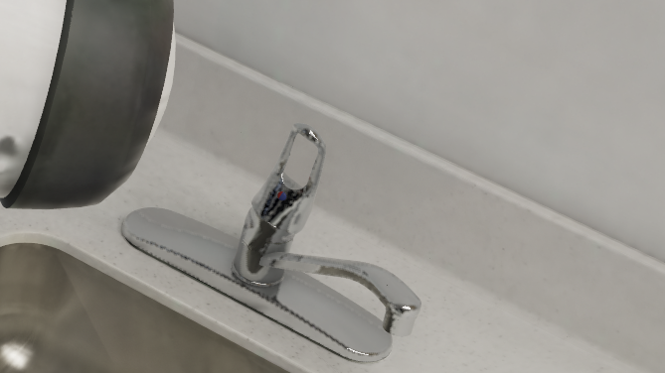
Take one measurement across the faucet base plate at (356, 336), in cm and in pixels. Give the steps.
True size ≈ 25.6 cm
Edges: (129, 213), (391, 351)
Size in the image = √((391 - 129)² + (351 - 213)²) = 296 px
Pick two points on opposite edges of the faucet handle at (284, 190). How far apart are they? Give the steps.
True size ≈ 4.3 cm
Edges: (265, 180), (313, 206)
Size in the image = √((313 - 265)² + (206 - 180)²) = 55 px
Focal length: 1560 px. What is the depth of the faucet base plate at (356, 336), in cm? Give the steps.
Depth = focal length × true size / size in the image = 1560 × 25.6 / 296 = 134.9 cm
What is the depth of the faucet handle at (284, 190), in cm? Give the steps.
Depth = focal length × true size / size in the image = 1560 × 4.3 / 55 = 122.0 cm
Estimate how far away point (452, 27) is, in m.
1.291
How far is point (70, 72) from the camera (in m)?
0.484
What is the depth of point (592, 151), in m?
1.277
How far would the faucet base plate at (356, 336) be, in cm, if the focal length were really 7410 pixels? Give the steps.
Depth = focal length × true size / size in the image = 7410 × 25.6 / 296 = 640.9 cm
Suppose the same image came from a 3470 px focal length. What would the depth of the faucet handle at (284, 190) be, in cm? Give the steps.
Depth = focal length × true size / size in the image = 3470 × 4.3 / 55 = 271.3 cm
